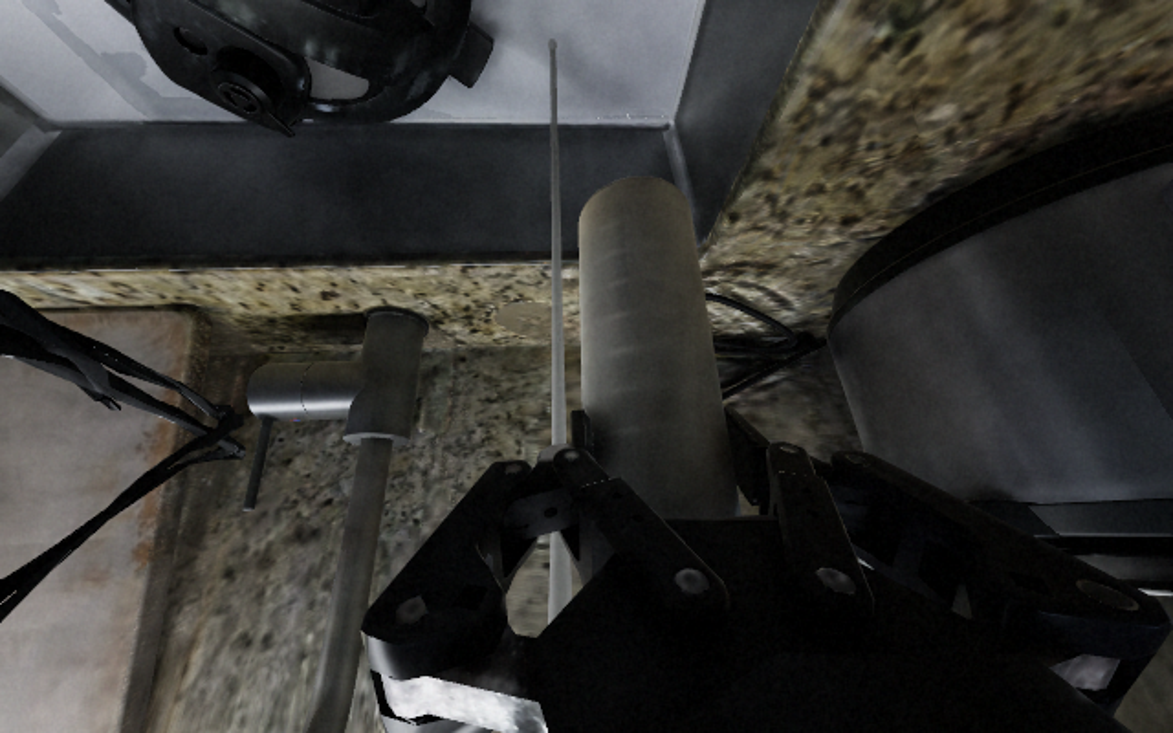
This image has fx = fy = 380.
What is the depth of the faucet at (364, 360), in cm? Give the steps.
Real size ≈ 10.8 cm
Edges: (350, 443), (373, 308)
Size in pixels = sqrt((373 - 350)^2 + (443 - 308)^2) = 137 px
Distance from the camera = focal length * real size / size in pixels = 380 * 10.8 / 137 = 30.0 cm
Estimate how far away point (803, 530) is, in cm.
7.7
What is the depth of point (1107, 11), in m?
0.151
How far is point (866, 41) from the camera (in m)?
0.156
